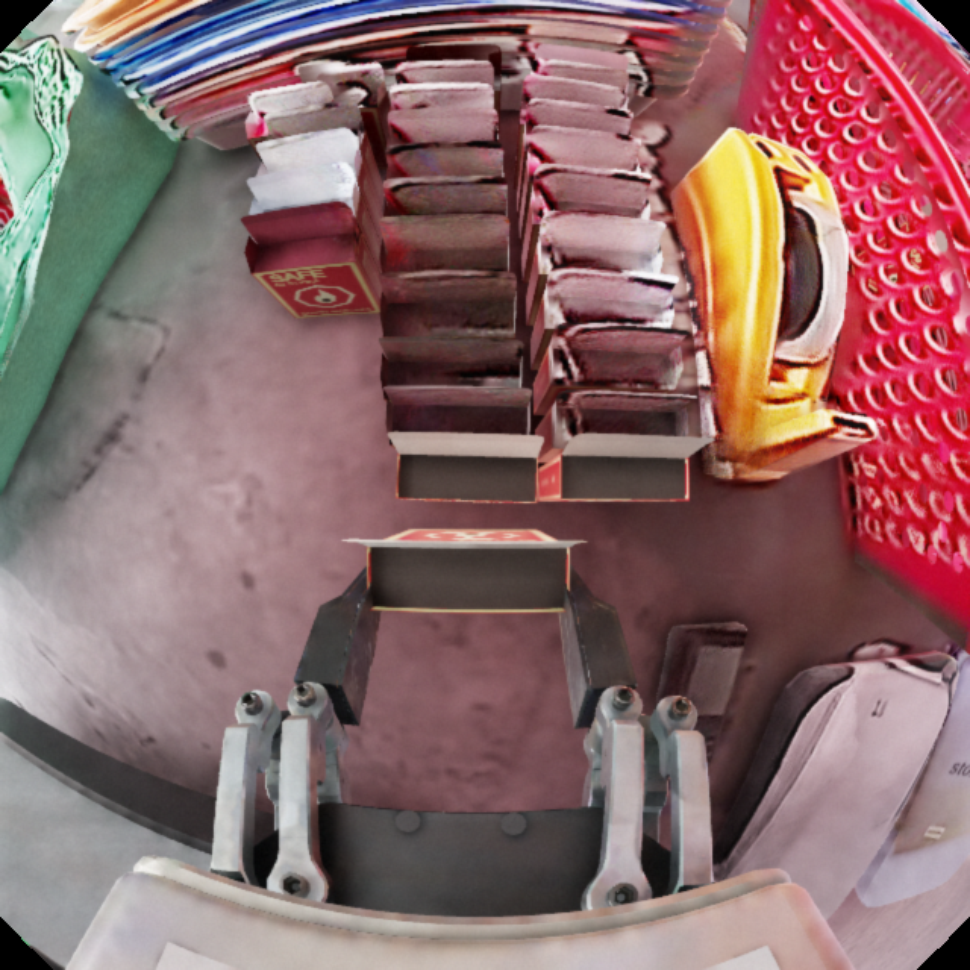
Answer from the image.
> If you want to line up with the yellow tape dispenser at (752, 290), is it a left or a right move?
Hmm, right.
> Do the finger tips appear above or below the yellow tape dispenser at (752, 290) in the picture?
The finger tips appear below the yellow tape dispenser at (752, 290) in the picture.
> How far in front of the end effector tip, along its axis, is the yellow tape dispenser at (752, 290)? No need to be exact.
I'd say 0.09 metres.
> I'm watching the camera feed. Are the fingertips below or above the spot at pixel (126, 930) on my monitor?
The fingertips appear above the spot at pixel (126, 930) in the camera image.
